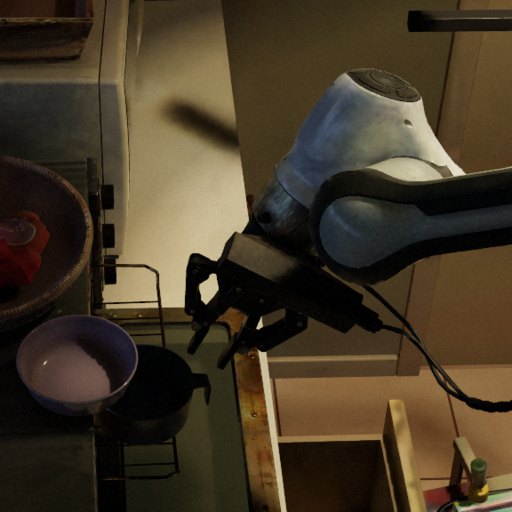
Can you estimate how wide the bowl near (x=92, y=353) actually is in feet? Return JSON.
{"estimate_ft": 0.4}
How far does the camera sit from the bowl near (x=92, y=353) in feet? Return JSON.
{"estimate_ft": 4.6}
